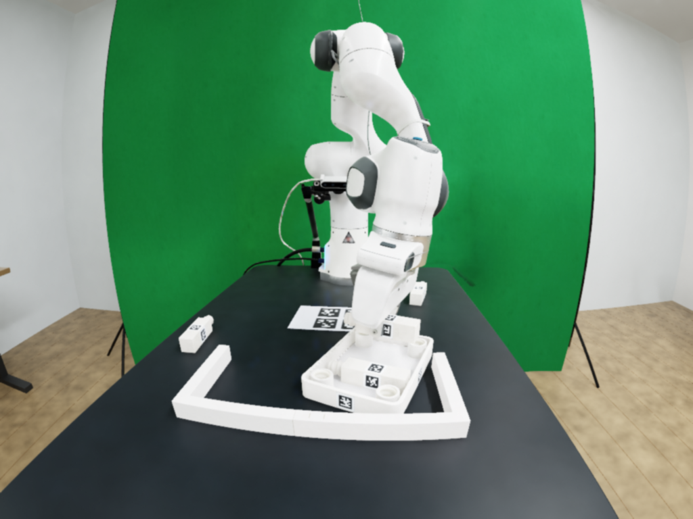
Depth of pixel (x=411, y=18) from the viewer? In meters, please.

1.25 metres

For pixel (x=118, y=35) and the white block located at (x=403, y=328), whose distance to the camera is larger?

pixel (x=118, y=35)

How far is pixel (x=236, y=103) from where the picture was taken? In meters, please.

1.36 metres

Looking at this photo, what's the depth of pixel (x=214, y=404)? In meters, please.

0.38 metres

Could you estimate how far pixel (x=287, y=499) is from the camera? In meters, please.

0.28 metres

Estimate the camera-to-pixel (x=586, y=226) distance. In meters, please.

1.42 metres

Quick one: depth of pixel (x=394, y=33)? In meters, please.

1.28 metres

